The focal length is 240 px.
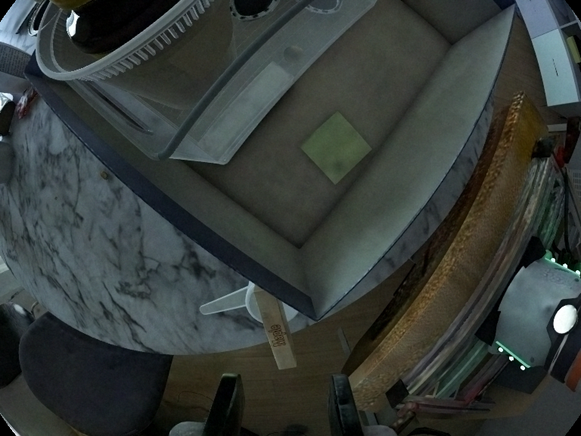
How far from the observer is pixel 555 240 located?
0.278 m

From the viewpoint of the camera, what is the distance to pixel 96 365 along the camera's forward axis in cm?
39.0

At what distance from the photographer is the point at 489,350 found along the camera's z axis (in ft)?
0.803

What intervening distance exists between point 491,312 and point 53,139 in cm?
63.6

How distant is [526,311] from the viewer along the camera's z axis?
7.47 inches

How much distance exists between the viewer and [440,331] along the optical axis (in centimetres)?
29.0

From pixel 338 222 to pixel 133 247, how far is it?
0.679ft

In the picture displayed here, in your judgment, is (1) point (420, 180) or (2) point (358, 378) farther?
(2) point (358, 378)

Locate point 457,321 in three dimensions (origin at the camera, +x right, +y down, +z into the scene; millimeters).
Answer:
(246, 152, 274)

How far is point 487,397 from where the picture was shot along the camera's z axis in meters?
0.345

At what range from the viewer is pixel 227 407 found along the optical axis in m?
0.063

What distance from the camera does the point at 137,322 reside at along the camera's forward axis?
0.759 ft

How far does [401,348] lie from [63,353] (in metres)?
0.760

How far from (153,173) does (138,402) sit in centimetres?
58.4

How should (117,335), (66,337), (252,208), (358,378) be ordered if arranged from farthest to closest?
(66,337) → (358,378) → (117,335) → (252,208)

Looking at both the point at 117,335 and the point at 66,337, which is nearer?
the point at 117,335

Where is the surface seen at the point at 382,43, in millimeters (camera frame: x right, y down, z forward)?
(94, -179, 190)
